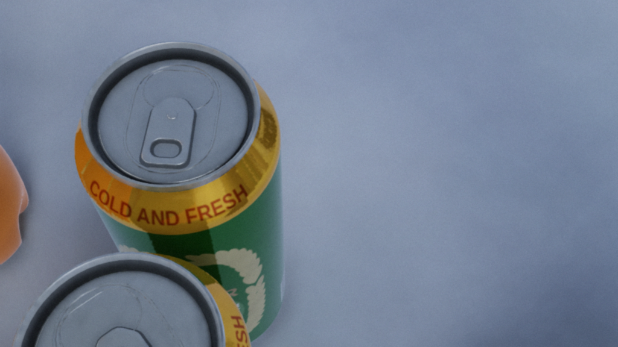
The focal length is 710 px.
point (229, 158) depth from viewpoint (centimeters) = 22
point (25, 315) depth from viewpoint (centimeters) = 19
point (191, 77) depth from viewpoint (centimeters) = 23
